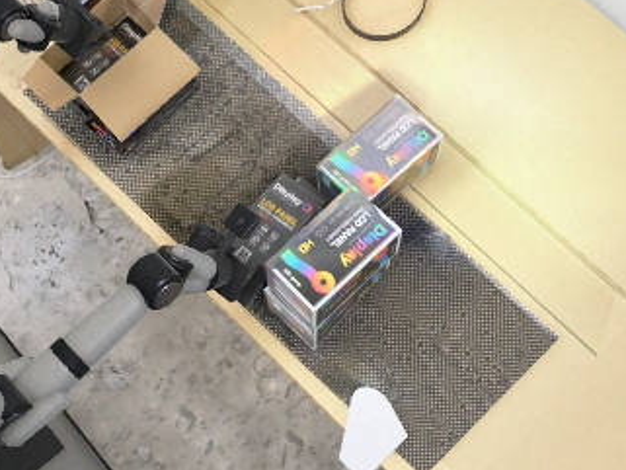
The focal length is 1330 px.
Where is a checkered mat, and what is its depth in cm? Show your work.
Position in the image: (422, 352)
Endpoints: (334, 393), (468, 253)
Size in pixels = sqrt((468 - 334)^2 + (393 - 253)^2) = 194 px
Actual size ≈ 31.4 cm
Distance from the camera = focal length * actual size / size in pixels = 1330 * 31.4 / 194 = 215.3 cm
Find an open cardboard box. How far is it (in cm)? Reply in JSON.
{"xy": [141, 92], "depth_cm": 216.1}
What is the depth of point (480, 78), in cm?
224.4
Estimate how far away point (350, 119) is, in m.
2.228
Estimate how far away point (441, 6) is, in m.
2.290
